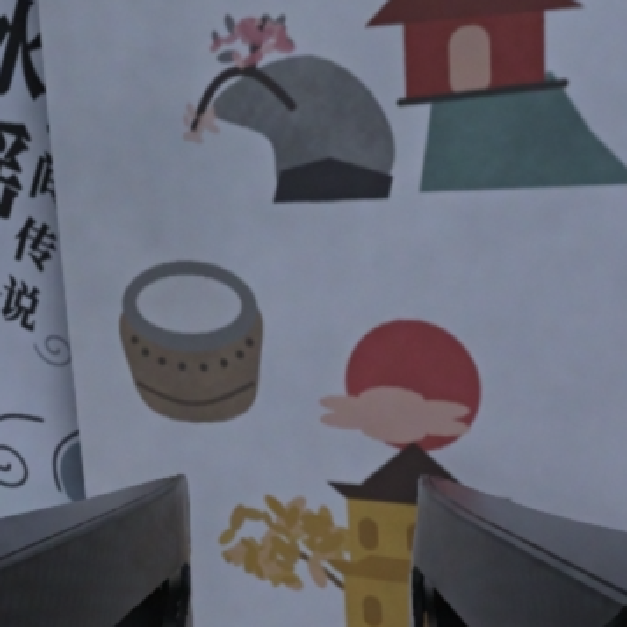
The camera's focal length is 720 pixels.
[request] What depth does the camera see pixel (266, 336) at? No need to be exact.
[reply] 15 centimeters.
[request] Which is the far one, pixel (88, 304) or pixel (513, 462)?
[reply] Pixel (88, 304).
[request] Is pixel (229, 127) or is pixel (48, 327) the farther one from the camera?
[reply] Pixel (48, 327).
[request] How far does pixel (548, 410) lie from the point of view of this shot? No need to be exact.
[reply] 13 centimeters.
